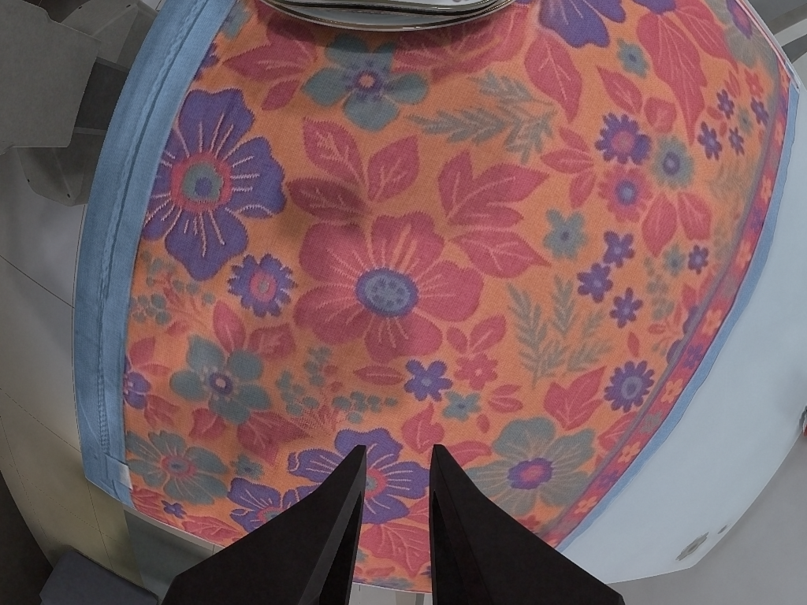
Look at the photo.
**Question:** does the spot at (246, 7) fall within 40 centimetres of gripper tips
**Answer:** Yes

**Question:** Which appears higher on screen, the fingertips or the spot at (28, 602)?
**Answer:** The fingertips

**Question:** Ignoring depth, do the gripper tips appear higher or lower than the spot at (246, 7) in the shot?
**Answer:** Lower

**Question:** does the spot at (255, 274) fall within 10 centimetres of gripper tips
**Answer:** No

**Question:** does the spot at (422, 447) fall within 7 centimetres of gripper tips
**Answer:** No

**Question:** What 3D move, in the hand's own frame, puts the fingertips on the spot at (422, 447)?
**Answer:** 1.4 centimetres to the right; 11.2 centimetres down; 13.0 centimetres forward

